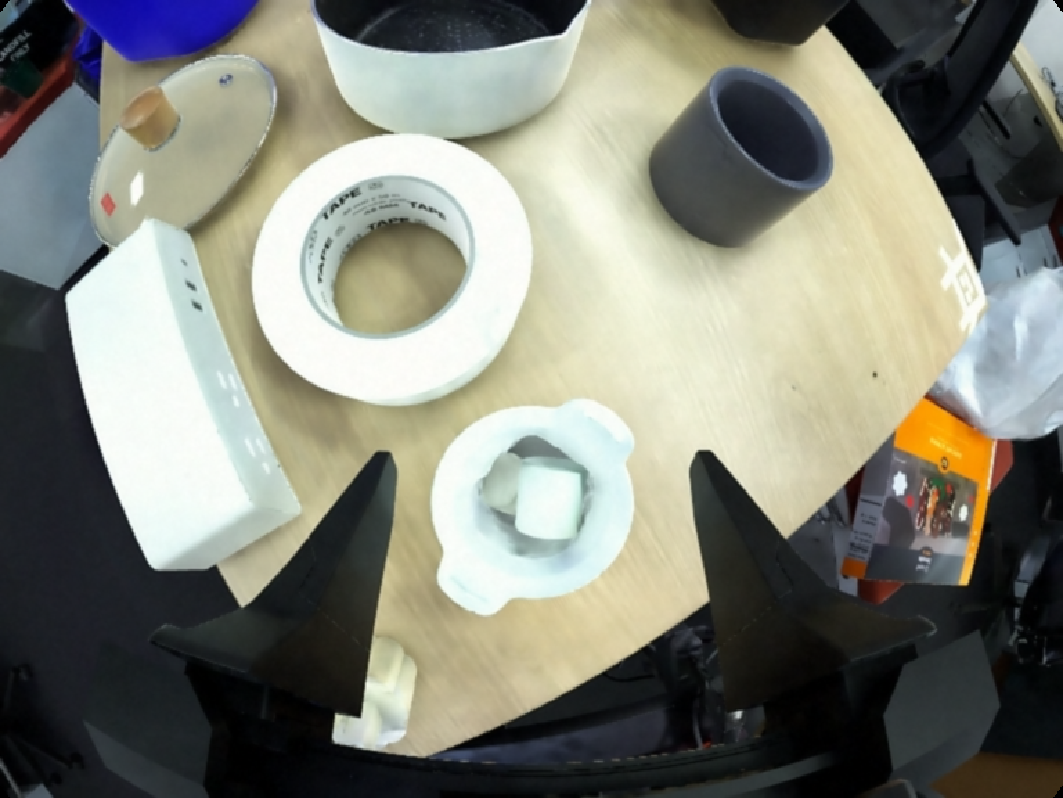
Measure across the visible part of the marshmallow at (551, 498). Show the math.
True size ≈ 2.8 cm
Edges: (517, 494), (583, 502)
Size in pixels = √((583 − 517)² + (502 − 494)²) = 66 px
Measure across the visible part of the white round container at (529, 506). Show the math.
True size ≈ 7.7 cm
Edges: (432, 516), (633, 497)
Size in pixels = √((633 − 432)² + (516 − 497)²) = 202 px
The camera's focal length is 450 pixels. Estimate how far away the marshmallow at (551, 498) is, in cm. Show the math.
Depth = focal length × true size ÷ size in pixels = 450 × 2.8 ÷ 66 = 19.1 cm
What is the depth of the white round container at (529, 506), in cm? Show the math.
Depth = focal length × true size ÷ size in pixels = 450 × 7.7 ÷ 202 = 17.2 cm
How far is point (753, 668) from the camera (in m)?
0.086
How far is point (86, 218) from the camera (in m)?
0.712
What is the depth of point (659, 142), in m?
0.249
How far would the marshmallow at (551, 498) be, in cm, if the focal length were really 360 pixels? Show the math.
Depth = focal length × true size ÷ size in pixels = 360 × 2.8 ÷ 66 = 15.3 cm
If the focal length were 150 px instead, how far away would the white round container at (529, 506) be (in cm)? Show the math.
Depth = focal length × true size ÷ size in pixels = 150 × 7.7 ÷ 202 = 5.7 cm
